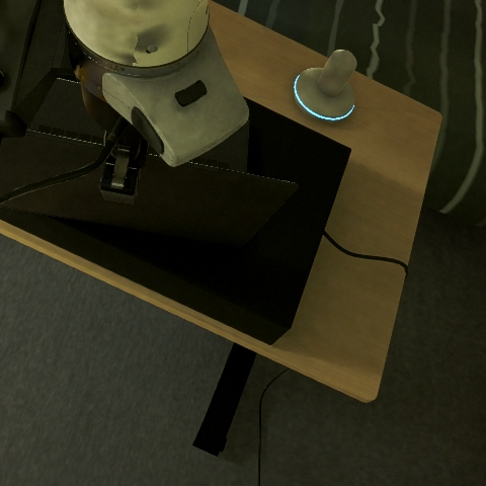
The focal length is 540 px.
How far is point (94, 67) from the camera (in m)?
0.327
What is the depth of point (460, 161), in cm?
191.4
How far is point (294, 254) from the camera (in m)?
0.804
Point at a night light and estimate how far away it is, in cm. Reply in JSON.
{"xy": [323, 89], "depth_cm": 102.8}
